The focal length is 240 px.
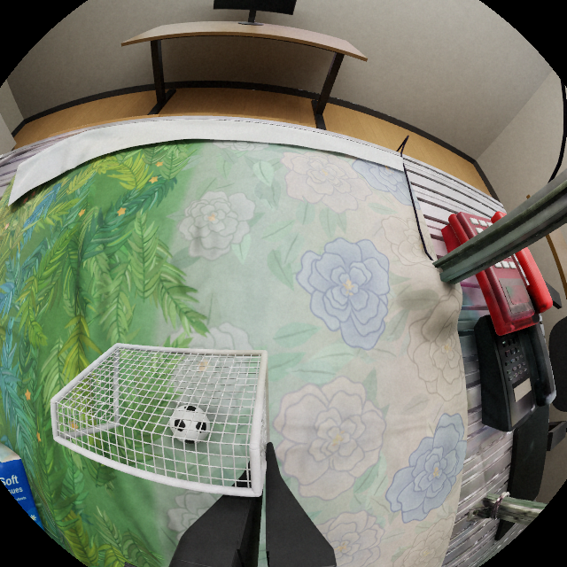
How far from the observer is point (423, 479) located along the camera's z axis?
18.8cm

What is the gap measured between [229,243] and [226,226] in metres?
0.02

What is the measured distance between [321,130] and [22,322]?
567 mm

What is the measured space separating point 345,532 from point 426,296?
0.30m

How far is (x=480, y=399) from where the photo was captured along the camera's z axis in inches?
9.54

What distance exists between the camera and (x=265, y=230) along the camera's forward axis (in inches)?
10.65

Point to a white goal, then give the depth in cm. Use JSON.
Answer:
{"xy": [256, 449], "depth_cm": 6.9}

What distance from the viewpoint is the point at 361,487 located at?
179mm

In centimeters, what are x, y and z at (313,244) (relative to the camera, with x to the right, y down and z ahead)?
(3.5, -4.6, 27.6)

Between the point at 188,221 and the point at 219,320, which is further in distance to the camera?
the point at 188,221

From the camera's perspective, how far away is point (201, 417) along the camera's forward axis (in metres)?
0.16

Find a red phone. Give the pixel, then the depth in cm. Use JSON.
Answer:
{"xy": [546, 301], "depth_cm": 19.4}

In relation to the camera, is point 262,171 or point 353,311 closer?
point 353,311

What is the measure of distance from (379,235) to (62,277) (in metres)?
0.42

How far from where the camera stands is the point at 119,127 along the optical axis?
0.967ft

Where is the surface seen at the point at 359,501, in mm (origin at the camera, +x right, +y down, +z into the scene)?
(83, 239, 172)

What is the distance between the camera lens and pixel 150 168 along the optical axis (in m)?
0.28

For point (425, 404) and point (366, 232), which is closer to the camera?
point (425, 404)

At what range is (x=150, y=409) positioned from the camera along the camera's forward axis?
0.579 feet

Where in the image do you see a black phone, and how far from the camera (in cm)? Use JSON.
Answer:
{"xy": [539, 345], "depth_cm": 21.3}

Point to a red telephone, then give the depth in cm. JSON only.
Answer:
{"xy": [505, 288], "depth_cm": 22.0}
